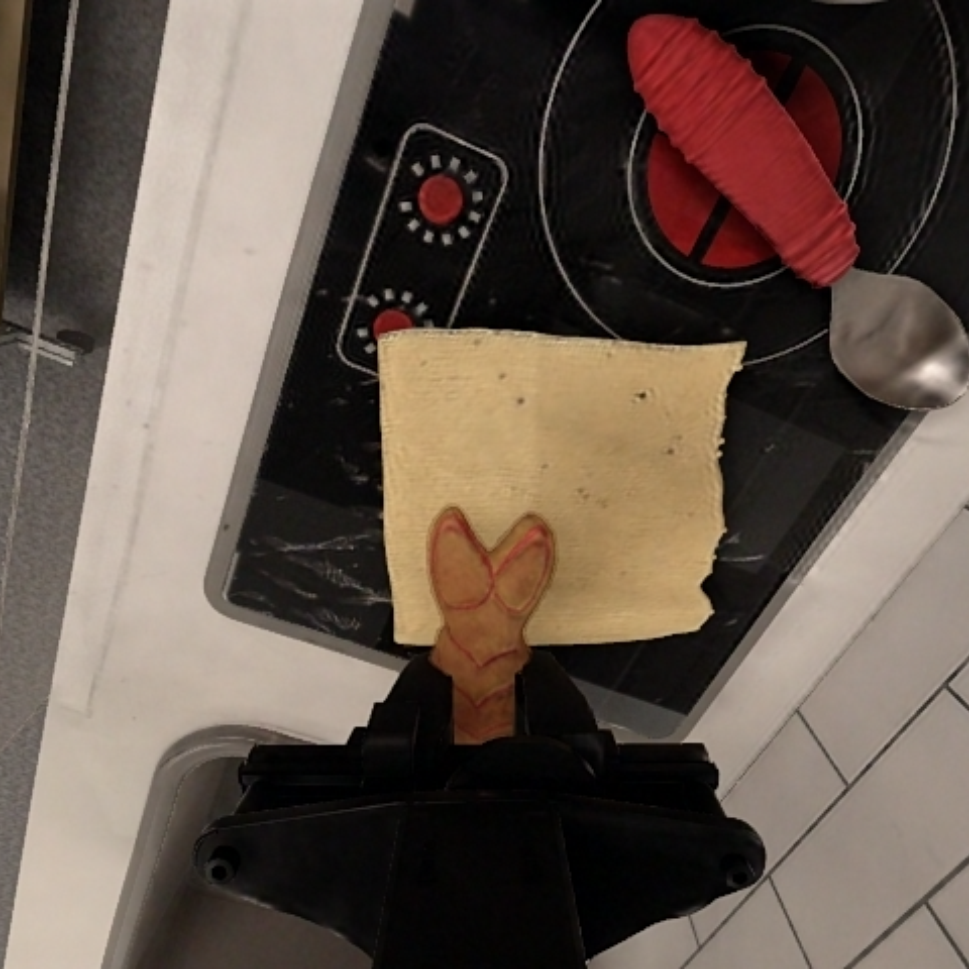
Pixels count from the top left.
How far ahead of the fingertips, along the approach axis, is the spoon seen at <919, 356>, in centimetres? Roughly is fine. 2 centimetres
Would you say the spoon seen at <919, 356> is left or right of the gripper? Right
